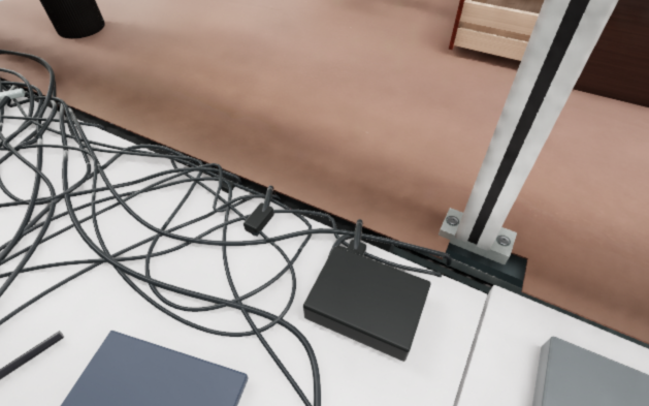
- Can you estimate how far the surface at (522, 387) is from the surface at (514, 376)? Use cm. A rough figure will do. Don't use digits.
- One centimetre.
- Quick one: the surface at (313, 204) or the surface at (514, 376), which is farther out from the camera?
- The surface at (313, 204).
- Which is at less depth: the surface at (384, 29) or the surface at (219, 138)?
- The surface at (219, 138).
